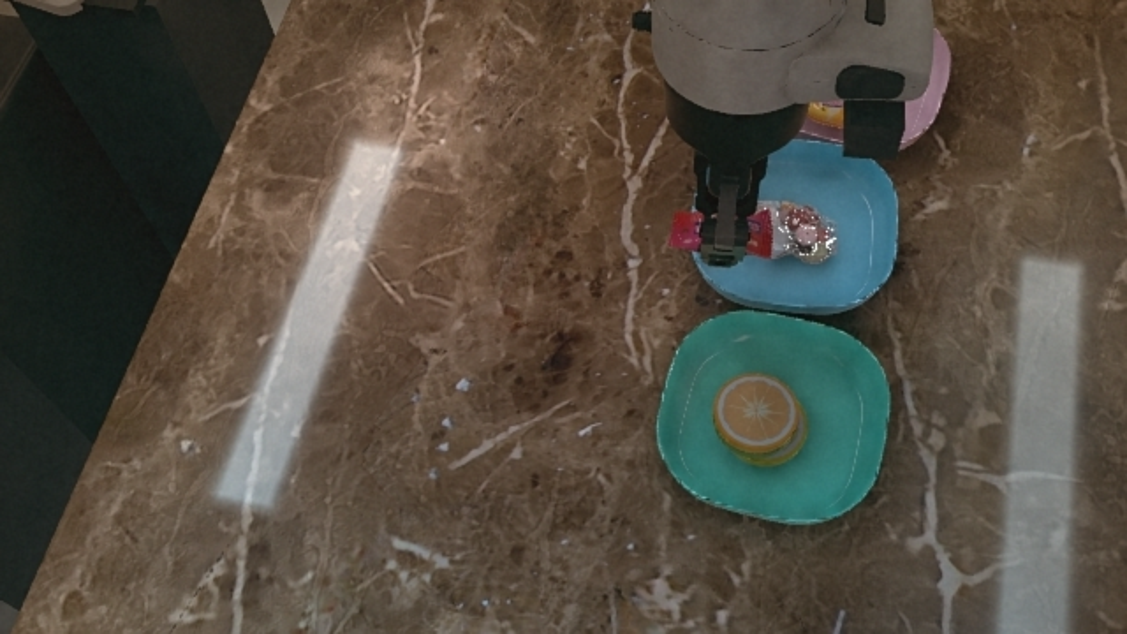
<question>Estimate the orange citrus slice at 747,420's real width, not how big it looks in the image. (in millimetres)</question>
<answer>50</answer>
<question>Work out how far the yellow citrus slice at 800,428 is from the camera's viewpoint. (in millimetres)</question>
<answer>704</answer>
